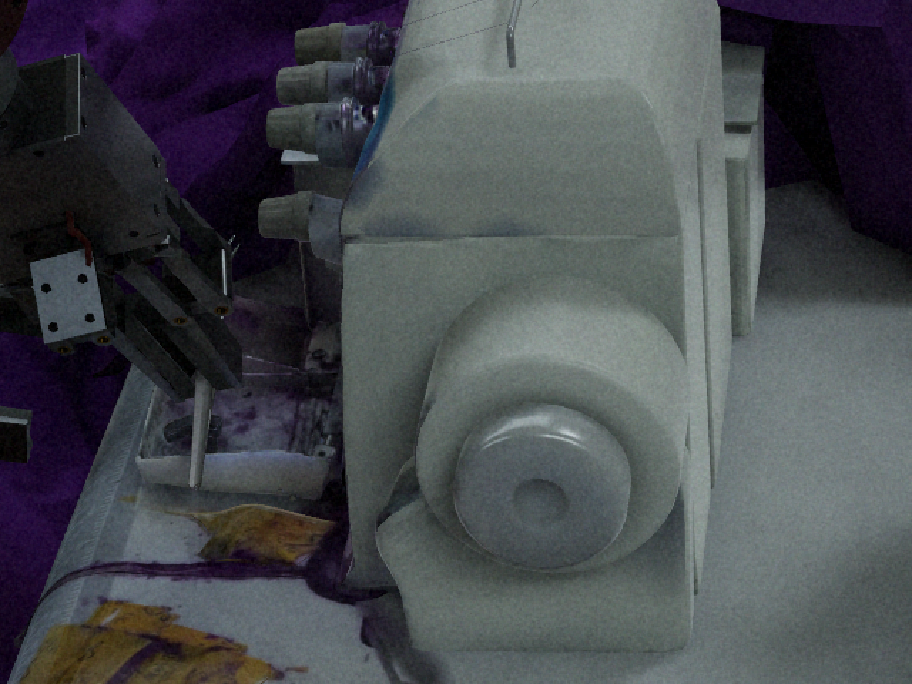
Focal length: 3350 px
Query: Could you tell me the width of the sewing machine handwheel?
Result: 0.07 m
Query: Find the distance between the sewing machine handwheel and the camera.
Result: 1.24 m
